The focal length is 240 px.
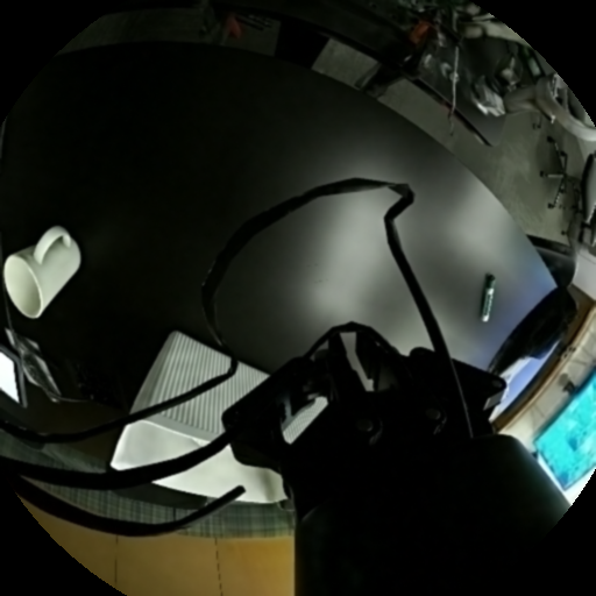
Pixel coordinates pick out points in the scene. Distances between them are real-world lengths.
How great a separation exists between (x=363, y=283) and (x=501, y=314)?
1.537 feet

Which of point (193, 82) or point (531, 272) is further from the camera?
point (531, 272)

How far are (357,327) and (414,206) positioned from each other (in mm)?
275

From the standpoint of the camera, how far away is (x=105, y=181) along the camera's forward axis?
0.199m

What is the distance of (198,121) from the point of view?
19.5 centimetres

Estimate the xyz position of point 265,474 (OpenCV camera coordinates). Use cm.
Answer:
(-8.1, 44.8, 48.2)

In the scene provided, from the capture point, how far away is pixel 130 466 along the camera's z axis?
290 mm

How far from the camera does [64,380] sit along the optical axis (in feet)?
1.115

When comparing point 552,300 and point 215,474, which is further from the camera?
point 552,300

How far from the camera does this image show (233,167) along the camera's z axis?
0.231 m

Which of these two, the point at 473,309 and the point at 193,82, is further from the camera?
the point at 473,309

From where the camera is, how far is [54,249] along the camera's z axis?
17.5 cm

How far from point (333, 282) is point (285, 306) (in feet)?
0.250

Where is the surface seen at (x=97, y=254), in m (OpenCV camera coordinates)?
(-0.279, -0.061, 0.242)

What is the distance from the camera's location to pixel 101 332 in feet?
0.992

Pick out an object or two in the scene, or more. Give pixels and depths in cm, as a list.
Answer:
- white mug [32, 279]: 17.1 cm

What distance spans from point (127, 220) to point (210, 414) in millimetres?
261

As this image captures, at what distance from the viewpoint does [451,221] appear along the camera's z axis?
0.310m
